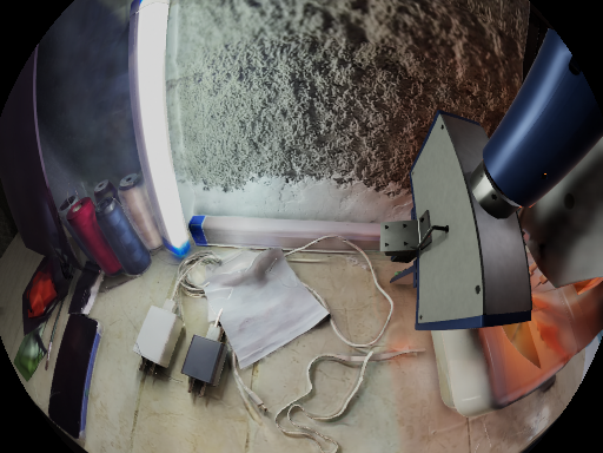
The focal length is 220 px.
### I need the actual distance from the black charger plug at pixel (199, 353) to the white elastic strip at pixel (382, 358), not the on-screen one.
Approximately 18.4 cm

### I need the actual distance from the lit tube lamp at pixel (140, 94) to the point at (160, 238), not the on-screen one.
Approximately 20.3 cm

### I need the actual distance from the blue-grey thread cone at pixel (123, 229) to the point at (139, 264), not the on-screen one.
Approximately 6.0 cm

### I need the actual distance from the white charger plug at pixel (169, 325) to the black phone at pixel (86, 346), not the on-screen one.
Approximately 13.7 cm

